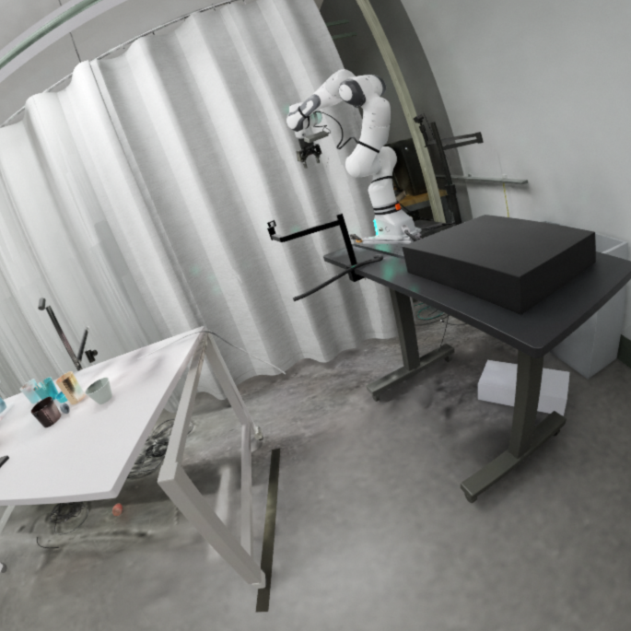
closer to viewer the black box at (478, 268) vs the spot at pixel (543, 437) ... black box at (478, 268)
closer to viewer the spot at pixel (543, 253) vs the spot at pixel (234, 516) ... spot at pixel (543, 253)
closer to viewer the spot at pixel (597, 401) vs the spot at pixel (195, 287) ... spot at pixel (597, 401)
